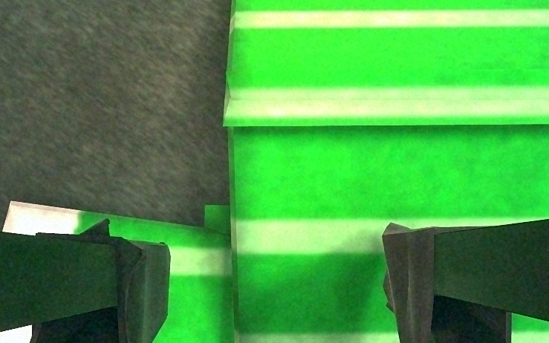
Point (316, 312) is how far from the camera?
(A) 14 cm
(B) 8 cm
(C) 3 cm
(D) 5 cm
(A) 14 cm
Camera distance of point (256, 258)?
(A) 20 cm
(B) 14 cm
(B) 14 cm
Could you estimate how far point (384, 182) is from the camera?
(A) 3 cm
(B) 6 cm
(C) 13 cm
(C) 13 cm
